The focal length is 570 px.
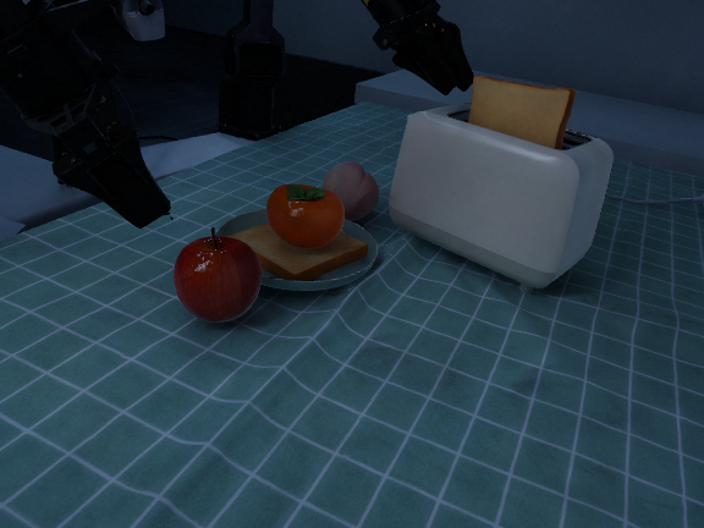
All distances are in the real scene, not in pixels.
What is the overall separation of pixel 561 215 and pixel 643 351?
0.515 ft

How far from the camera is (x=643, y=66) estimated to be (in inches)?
64.66

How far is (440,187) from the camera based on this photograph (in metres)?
0.656

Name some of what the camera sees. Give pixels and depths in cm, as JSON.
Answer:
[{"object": "red apple", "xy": [220, 296], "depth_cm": 49.2}, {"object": "round plate", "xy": [336, 281], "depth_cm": 58.0}, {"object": "orange persimmon", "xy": [291, 202], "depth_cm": 59.5}]

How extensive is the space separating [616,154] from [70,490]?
3.995 feet

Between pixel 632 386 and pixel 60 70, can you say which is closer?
pixel 60 70

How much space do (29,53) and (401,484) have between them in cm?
36.0

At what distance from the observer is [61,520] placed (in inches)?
13.40

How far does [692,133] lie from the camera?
1.373m

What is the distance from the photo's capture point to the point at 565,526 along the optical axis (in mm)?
372

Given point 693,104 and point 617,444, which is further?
point 693,104

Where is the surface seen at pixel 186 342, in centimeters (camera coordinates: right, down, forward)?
(-14.3, 6.8, 50.0)

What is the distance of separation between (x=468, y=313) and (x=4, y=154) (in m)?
0.913

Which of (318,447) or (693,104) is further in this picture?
(693,104)

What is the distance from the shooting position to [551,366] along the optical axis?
1.722 feet

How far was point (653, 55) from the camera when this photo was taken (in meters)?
1.622

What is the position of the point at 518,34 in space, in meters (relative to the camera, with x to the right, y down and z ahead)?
(0.512, -0.703, 1.752)

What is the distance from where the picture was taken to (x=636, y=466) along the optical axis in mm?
429
